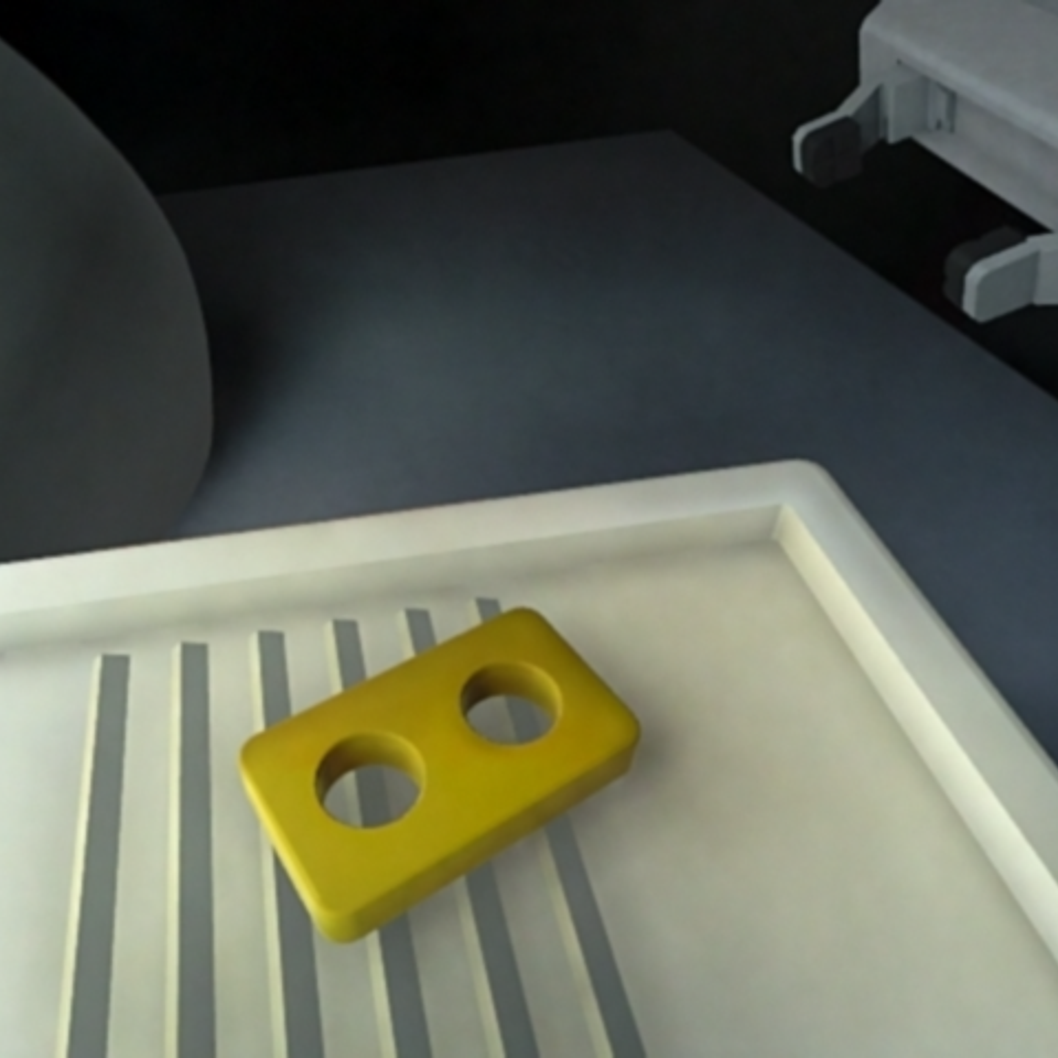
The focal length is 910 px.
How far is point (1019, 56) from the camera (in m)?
0.292
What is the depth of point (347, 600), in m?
0.148
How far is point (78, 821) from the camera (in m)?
0.119
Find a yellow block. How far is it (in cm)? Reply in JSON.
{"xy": [505, 655], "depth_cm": 12.0}
